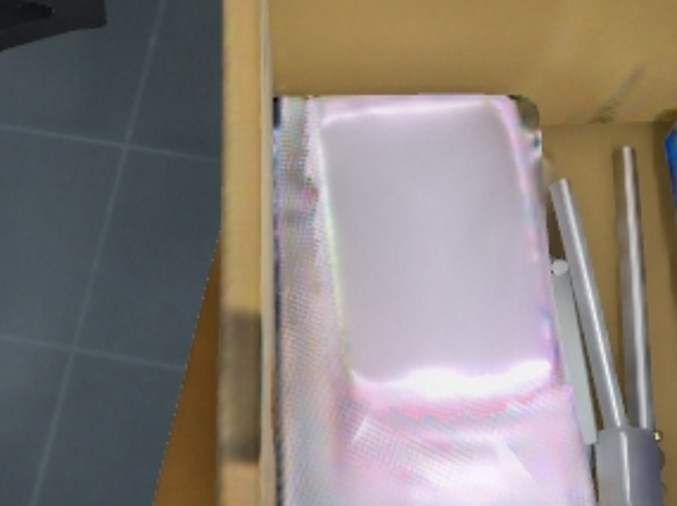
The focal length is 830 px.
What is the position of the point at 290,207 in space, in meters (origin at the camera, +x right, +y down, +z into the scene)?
(-0.013, -0.011, 0.223)

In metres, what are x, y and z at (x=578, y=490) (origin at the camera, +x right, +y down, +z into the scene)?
(0.057, 0.057, 0.196)

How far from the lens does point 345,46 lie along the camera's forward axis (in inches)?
9.11

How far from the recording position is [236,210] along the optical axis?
0.463ft

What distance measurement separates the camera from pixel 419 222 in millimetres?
224

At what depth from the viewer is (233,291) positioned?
0.447 feet

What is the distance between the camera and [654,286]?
10.20 inches

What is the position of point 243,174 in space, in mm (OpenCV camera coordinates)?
(-16, -13, 143)

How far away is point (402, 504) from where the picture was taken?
192mm

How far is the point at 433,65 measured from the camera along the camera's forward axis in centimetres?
24.2

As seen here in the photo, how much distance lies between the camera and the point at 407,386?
203 millimetres

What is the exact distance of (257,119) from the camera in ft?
0.484
